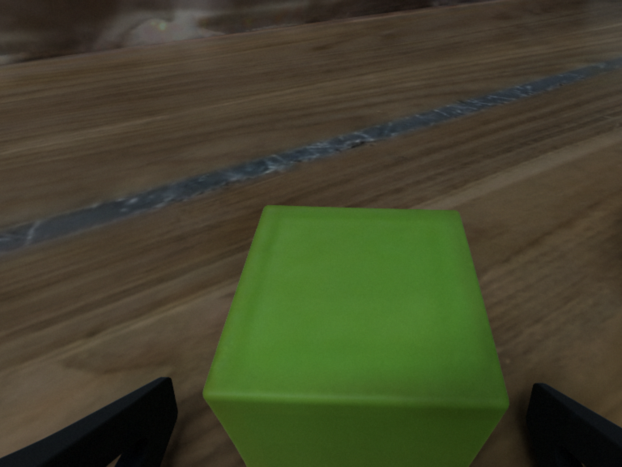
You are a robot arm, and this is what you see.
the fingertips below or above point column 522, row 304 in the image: Below.
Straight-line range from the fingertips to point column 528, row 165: 176 millimetres.
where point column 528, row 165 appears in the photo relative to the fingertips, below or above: Above.
